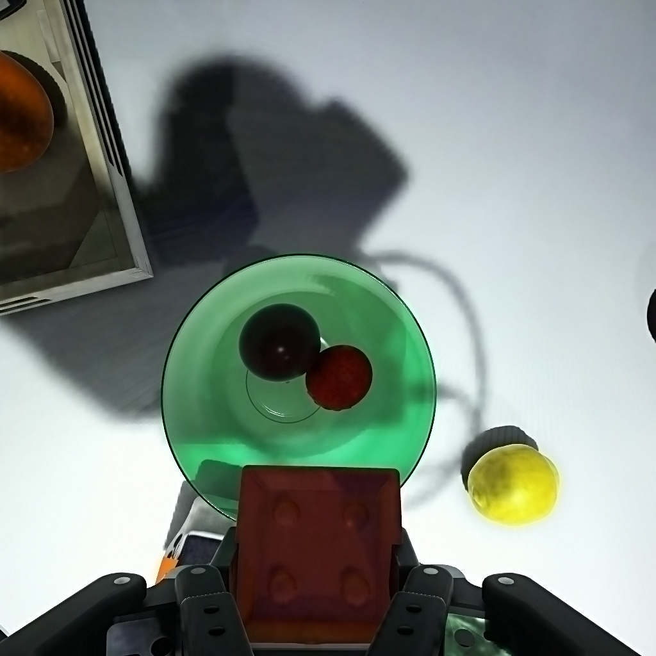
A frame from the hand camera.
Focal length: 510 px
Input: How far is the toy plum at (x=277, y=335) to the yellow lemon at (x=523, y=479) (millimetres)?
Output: About 184 mm.
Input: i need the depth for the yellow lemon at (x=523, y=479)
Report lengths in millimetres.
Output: About 330 mm.
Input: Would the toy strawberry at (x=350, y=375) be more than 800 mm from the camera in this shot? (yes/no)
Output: No.
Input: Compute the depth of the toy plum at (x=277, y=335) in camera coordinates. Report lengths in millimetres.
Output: About 303 mm.
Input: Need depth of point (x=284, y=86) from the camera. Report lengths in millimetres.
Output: About 363 mm.
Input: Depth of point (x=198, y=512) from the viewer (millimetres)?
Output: About 308 mm.
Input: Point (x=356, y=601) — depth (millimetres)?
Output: About 158 mm.
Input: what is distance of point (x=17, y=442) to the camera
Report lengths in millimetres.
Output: About 336 mm.
